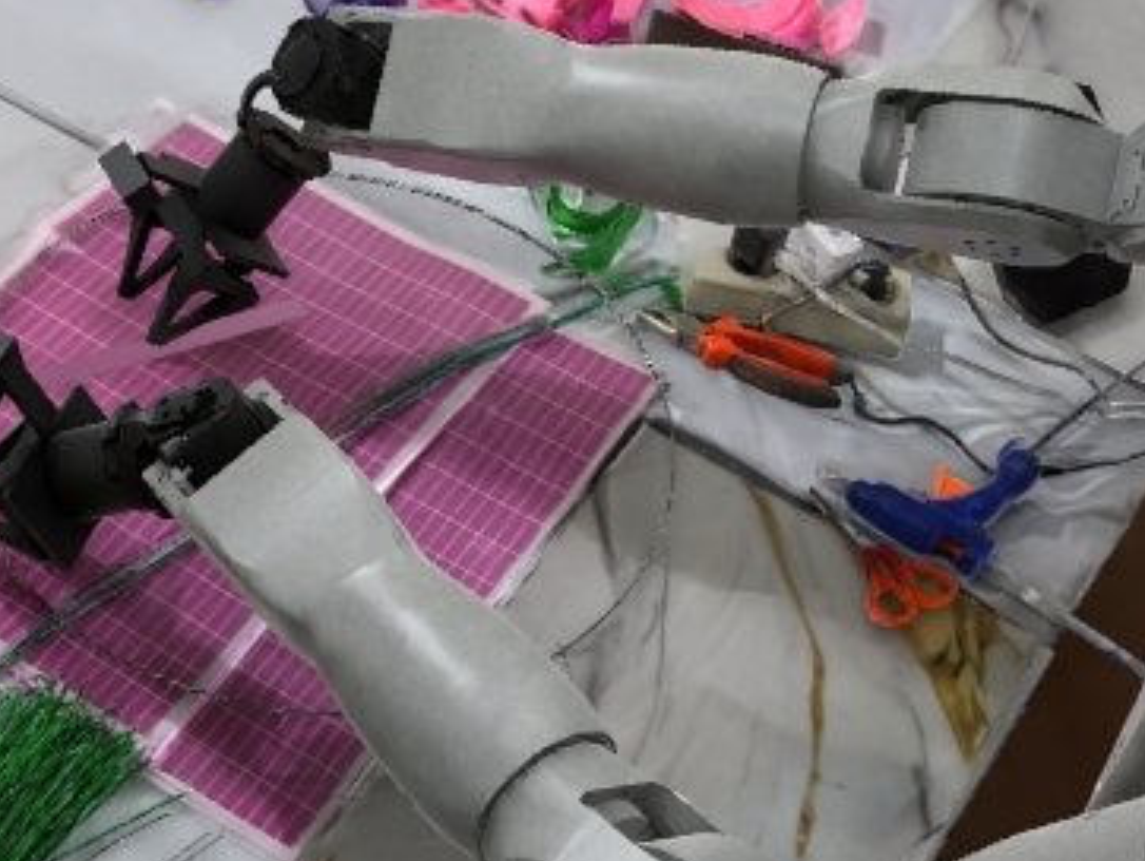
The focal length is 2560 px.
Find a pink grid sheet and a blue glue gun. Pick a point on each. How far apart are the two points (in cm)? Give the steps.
Pink grid sheet: at (466, 530), depth ≈ 171.5 cm
Blue glue gun: at (877, 508), depth ≈ 172.1 cm
Gap across the image ≈ 27.7 cm
Depth gap = 172.1 - 171.5 = 0.6 cm
Total distance = √(gap across the image² + depth gap²) = √(27.7² + 0.6²) = 27.7 cm
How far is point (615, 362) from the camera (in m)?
1.804
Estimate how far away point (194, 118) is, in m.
1.932
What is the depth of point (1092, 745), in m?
2.506
